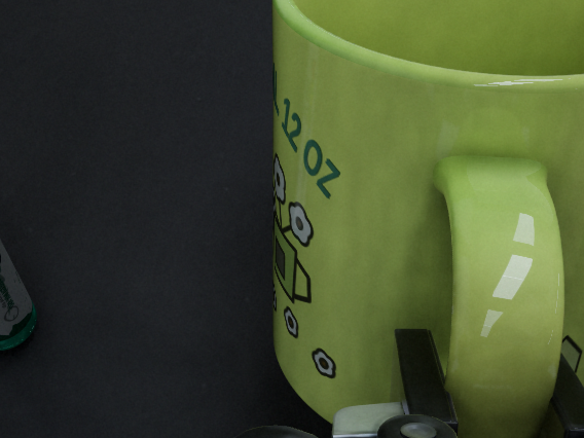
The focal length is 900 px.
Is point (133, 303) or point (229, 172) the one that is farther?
point (229, 172)

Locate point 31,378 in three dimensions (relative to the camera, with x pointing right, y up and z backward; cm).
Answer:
(-7.6, -4.7, -26.4)

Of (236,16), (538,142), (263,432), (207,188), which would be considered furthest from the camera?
(236,16)

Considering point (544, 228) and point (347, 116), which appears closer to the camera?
point (544, 228)

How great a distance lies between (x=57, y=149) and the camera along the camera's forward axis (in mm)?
315

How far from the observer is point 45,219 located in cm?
29.8

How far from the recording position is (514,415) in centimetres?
14.1

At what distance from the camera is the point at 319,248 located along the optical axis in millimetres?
186

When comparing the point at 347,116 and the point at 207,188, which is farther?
the point at 207,188

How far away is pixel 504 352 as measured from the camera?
0.449 feet

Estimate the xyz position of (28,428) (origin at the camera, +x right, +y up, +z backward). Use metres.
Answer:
(-0.075, -0.059, -0.255)

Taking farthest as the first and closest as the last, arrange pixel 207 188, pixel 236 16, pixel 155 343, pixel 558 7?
pixel 236 16, pixel 207 188, pixel 155 343, pixel 558 7

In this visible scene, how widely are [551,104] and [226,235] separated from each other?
0.523 feet

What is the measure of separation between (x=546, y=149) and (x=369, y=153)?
0.032 metres

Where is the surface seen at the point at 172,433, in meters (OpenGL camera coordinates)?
(-0.034, -0.061, -0.254)

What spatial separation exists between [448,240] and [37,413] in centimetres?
14.6

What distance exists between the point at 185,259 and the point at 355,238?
121 millimetres

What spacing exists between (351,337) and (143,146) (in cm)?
14.9

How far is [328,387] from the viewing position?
20.5 centimetres

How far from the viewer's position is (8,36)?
34.8 centimetres

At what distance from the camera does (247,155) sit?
0.313 m

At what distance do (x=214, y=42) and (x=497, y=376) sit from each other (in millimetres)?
236

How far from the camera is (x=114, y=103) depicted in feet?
1.075
